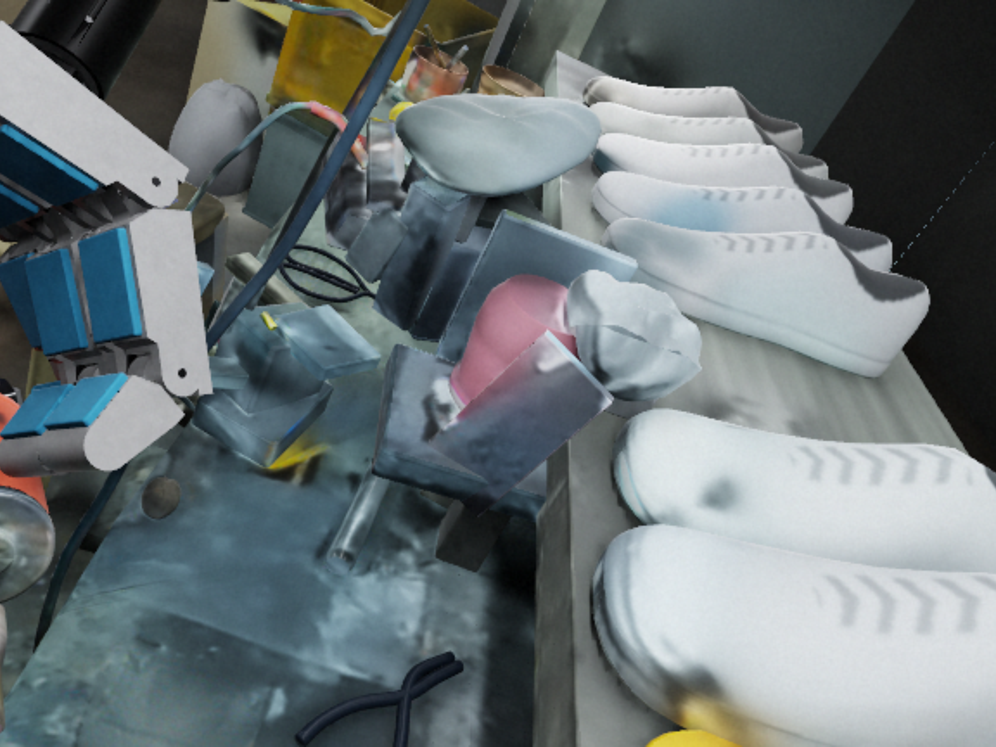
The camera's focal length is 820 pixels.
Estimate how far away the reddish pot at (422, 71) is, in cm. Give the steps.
Physical span ≈ 9.7 cm
Edge pixels: (408, 58), (463, 85)
Span in the image = sqrt((463 - 408)^2 + (85 - 58)^2) = 61 px
Distance from the camera = focal length * physical span / span in the image = 820 * 9.7 / 61 = 130.4 cm
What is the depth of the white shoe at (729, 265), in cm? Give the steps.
Physical span ≈ 27.0 cm
Edge pixels: (610, 224), (914, 331)
Span in the image = sqrt((914 - 610)^2 + (331 - 224)^2) = 322 px
Distance from the camera = focal length * physical span / span in the image = 820 * 27.0 / 322 = 68.8 cm
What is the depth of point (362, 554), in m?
0.602
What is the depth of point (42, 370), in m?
1.090
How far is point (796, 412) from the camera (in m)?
0.604
